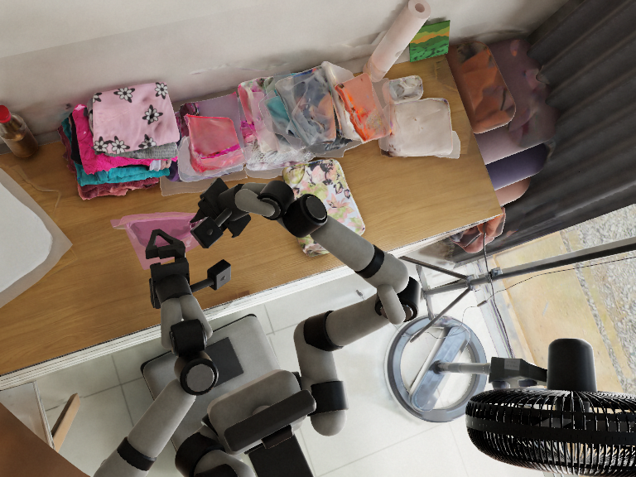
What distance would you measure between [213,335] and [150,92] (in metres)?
1.234

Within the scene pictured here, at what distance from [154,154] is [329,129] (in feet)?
1.356

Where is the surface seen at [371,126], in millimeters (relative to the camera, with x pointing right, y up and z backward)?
(133, 280, -1579)

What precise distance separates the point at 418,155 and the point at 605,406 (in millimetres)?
1045

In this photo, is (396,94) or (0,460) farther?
(396,94)

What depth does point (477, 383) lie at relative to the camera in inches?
108.69

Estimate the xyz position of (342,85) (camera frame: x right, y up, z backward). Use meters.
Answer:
(0.058, 0.364, -1.512)

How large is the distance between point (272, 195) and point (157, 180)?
490 mm

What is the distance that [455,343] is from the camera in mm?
2708

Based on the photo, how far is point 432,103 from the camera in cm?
168.3

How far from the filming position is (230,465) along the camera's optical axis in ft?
4.027

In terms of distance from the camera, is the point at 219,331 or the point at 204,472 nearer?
the point at 204,472

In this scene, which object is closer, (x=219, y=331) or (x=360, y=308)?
(x=360, y=308)

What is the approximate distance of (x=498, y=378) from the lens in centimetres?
218.4

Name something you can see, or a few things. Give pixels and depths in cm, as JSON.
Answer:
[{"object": "bagged orange garment", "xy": [364, 113], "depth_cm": 157.0}, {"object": "standing fan", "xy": [513, 378], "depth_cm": 210.3}, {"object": "tripod stand", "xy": [466, 281], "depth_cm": 237.4}]

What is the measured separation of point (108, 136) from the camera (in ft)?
4.360

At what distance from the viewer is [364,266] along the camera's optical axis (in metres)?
1.171

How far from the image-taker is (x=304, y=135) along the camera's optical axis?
4.874 ft
